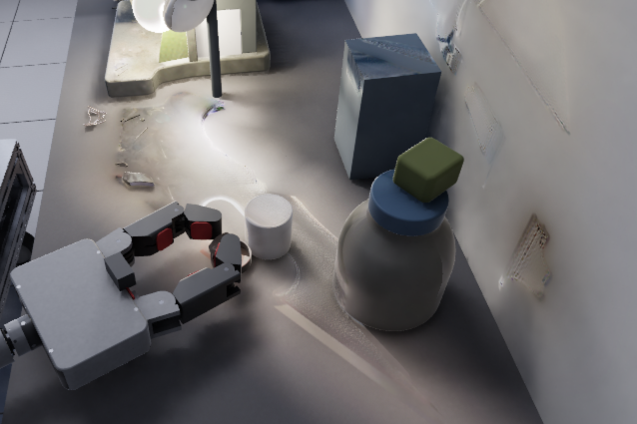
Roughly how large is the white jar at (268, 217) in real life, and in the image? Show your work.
True size ≈ 9.6 cm
Edge pixels: (268, 193), (268, 259)
Apparent size = 259 - 193 = 66 px
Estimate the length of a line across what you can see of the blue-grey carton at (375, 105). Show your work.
True size ≈ 15.5 cm
Edge pixels: (338, 101), (431, 111)
Apparent size = sqrt((431 - 338)^2 + (111 - 101)^2) = 94 px
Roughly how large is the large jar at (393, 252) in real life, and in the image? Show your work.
True size ≈ 14.3 cm
Edge pixels: (340, 232), (450, 275)
Apparent size = sqrt((450 - 340)^2 + (275 - 232)^2) = 118 px
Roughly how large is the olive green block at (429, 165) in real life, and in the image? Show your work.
True size ≈ 7.0 cm
Edge pixels: (410, 194), (443, 144)
Apparent size = sqrt((443 - 410)^2 + (194 - 144)^2) = 60 px
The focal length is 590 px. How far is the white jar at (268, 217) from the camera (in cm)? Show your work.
Distance = focal length * true size / apparent size = 590 * 9.6 / 66 = 85.8 cm
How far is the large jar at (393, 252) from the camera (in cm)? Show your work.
Distance = focal length * true size / apparent size = 590 * 14.3 / 118 = 71.5 cm
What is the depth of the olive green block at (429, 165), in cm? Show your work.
Distance = focal length * true size / apparent size = 590 * 7.0 / 60 = 68.8 cm
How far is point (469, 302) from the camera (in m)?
0.80
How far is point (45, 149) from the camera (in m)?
2.14
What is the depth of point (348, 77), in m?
0.91
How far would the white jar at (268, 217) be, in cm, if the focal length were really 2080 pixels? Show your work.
Distance = focal length * true size / apparent size = 2080 * 9.6 / 66 = 302.5 cm
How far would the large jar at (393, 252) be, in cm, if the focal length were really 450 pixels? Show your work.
Distance = focal length * true size / apparent size = 450 * 14.3 / 118 = 54.5 cm
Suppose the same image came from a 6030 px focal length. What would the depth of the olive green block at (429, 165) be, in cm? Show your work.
Distance = focal length * true size / apparent size = 6030 * 7.0 / 60 = 703.5 cm
